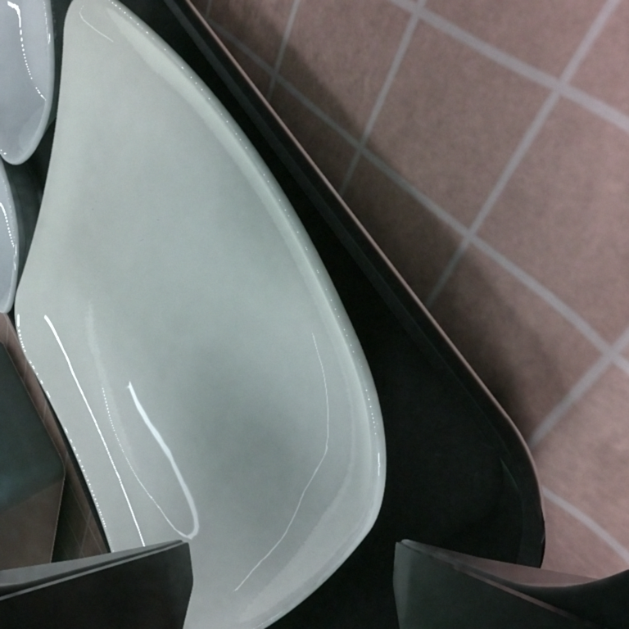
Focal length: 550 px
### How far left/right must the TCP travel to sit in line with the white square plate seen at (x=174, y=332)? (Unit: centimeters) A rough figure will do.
6 cm left, more or less.

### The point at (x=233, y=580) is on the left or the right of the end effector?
My answer: left.

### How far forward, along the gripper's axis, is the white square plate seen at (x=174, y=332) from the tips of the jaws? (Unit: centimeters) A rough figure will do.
The white square plate seen at (x=174, y=332) is 14 cm ahead.

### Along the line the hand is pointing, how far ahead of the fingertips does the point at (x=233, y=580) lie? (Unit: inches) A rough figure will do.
Close to 3 in.

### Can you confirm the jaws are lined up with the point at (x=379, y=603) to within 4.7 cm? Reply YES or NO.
NO.

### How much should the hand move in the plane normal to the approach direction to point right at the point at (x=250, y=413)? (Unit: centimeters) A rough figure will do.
In the end effector's frame, pointing the fingers straight at the point at (x=250, y=413) calls for a shift of 2 cm left and 3 cm down.

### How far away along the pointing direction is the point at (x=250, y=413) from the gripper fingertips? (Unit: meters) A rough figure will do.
About 0.09 m along the axis.

